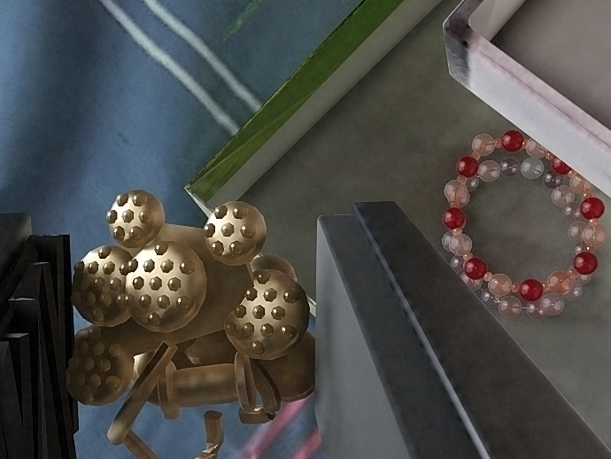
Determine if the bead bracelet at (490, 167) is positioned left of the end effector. No
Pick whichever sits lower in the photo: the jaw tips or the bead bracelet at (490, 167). The jaw tips.
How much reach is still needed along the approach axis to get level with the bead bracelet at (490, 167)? 26.4 cm forward.
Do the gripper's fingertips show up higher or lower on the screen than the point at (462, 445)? Higher.
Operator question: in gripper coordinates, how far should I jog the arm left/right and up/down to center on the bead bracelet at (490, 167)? 10.6 cm right, 5.3 cm down.
